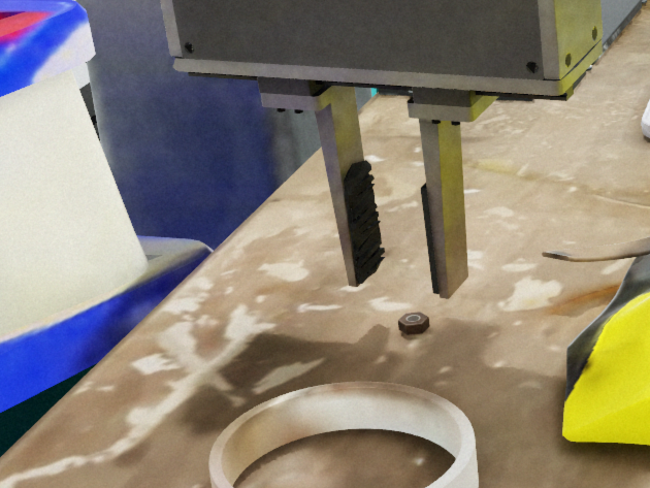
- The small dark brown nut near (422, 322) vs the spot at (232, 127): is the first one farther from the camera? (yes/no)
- No
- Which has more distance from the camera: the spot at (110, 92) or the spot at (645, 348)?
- The spot at (110, 92)
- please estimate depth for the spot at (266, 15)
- 63.2 centimetres
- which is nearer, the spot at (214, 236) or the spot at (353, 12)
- The spot at (353, 12)
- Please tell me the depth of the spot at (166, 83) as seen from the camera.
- 110.3 centimetres
